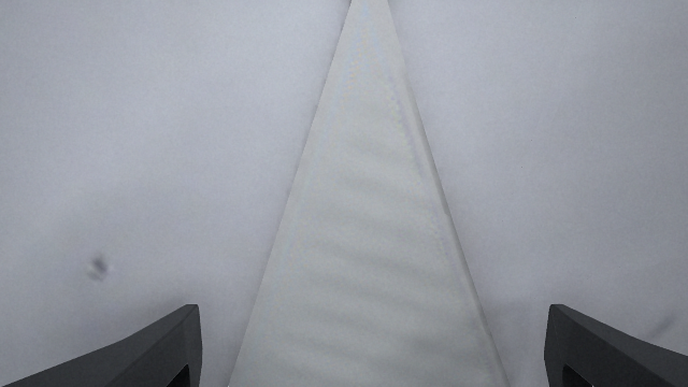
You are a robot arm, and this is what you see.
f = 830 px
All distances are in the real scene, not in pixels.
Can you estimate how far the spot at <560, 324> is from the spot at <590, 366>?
1.9 centimeters
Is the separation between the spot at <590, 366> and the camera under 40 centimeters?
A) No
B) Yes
B) Yes
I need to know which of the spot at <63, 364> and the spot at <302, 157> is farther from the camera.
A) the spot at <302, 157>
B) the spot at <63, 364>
A) the spot at <302, 157>
